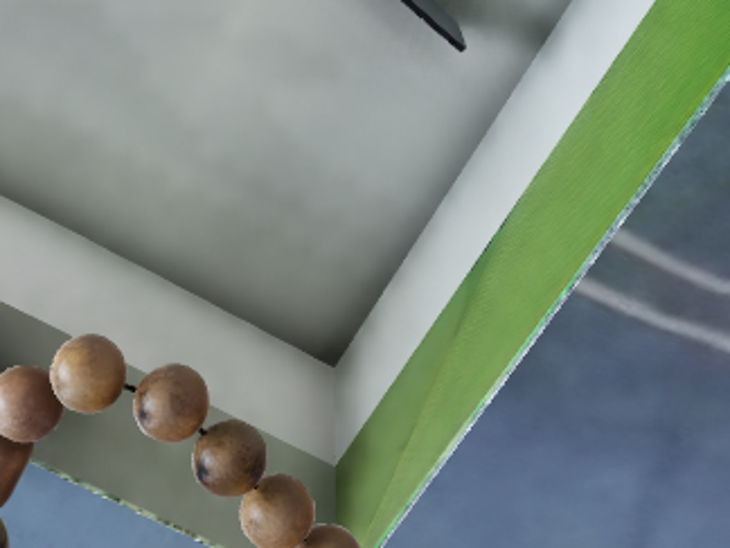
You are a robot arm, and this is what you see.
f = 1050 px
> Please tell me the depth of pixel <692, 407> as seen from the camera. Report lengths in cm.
The depth of pixel <692, 407> is 24.7 cm.
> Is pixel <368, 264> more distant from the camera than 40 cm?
no
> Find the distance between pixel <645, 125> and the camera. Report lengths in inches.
Pixel <645, 125> is at a depth of 5.9 in.
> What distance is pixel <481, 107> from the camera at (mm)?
The range from the camera to pixel <481, 107> is 211 mm.
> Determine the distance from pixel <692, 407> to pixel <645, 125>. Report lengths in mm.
The distance separating pixel <692, 407> and pixel <645, 125> is roughly 113 mm.
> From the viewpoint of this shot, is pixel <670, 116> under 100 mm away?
no
